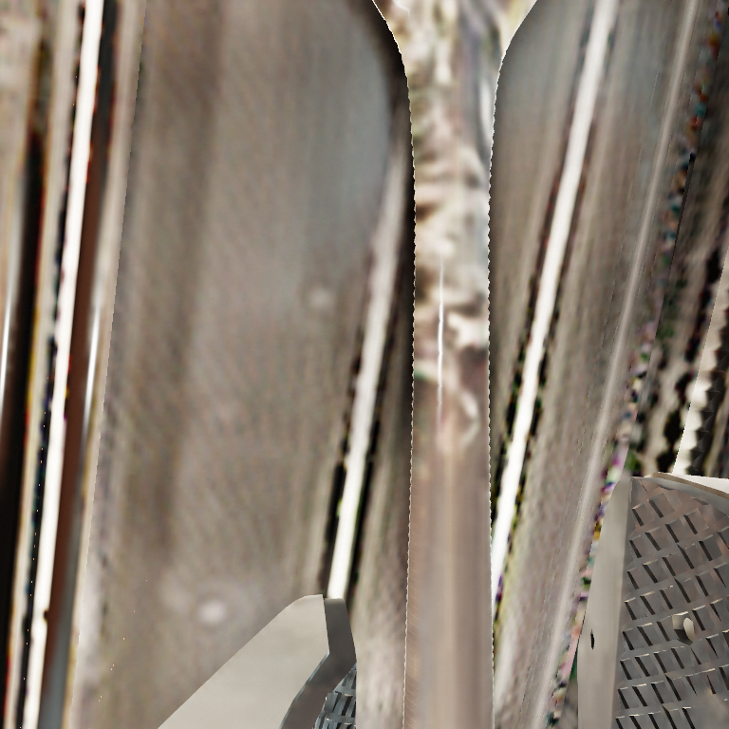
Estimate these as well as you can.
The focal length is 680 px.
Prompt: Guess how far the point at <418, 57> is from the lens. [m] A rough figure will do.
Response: around 0.08m

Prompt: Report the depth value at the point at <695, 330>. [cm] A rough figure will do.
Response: around 11cm

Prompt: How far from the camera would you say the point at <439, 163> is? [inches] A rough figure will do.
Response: around 3in

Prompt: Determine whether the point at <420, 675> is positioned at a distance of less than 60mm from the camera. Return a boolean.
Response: false

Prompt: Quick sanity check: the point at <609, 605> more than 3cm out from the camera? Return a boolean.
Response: true

